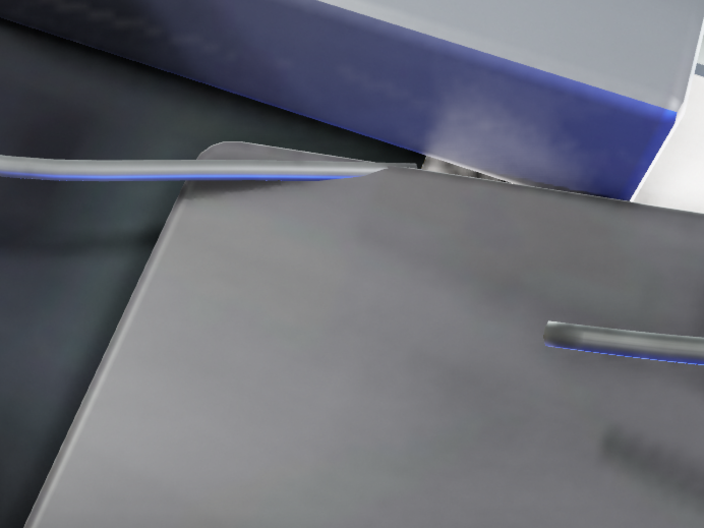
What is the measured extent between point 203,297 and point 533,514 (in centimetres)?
6.7

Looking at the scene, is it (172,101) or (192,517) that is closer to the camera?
(192,517)

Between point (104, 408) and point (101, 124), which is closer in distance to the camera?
point (104, 408)

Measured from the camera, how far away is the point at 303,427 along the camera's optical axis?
0.651 ft

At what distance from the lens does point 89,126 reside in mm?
232

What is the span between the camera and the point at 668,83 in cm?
19.7

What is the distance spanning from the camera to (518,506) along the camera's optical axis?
0.641 feet

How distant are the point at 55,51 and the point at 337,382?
9.3 centimetres

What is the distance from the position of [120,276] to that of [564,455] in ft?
0.283

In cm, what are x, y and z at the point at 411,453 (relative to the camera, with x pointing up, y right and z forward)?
(-3.2, 1.0, 19.8)

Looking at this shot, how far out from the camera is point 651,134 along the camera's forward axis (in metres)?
0.202

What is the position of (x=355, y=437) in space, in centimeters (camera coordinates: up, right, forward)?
(-2.9, 0.1, 19.8)

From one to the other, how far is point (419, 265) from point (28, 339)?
7.2cm

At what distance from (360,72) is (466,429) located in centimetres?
6.7

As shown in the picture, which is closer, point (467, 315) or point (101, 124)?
point (467, 315)

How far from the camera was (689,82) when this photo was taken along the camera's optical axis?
200mm

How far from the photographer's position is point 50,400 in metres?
0.208

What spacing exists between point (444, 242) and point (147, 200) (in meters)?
0.058

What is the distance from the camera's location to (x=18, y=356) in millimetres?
211

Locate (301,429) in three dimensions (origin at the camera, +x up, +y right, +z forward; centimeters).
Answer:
(-2.8, -0.8, 19.8)

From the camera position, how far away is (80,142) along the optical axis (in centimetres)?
23.0
